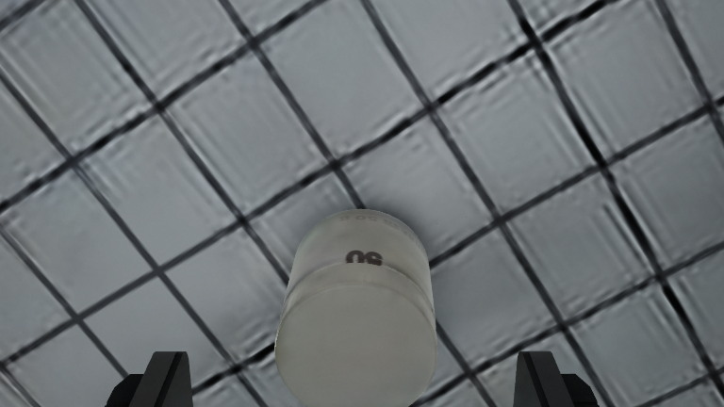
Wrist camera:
When the surface at (579,391) and the whitish jar at (361,234) are compared by camera distance, the farther is the whitish jar at (361,234).
Taking depth into account, the whitish jar at (361,234) and the surface at (208,36) are 3.1 in apart.
Along the camera's viewing axis, the surface at (208,36) is 9.6 in out.
From the viewpoint of this photo, the surface at (349,211) is 10.2 in away.
Relative to the camera, the surface at (115,149) sits at a depth of 10.2 in.
The camera depth at the surface at (349,182) is 10.3 in.
The surface at (480,182) is at a depth of 10.2 in.
The camera depth at the surface at (612,170) is 10.1 in.
